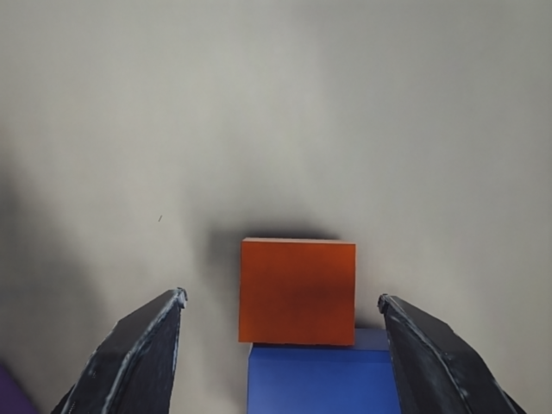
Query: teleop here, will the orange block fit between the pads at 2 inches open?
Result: Yes.
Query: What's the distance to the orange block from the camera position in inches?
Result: About 4 inches.
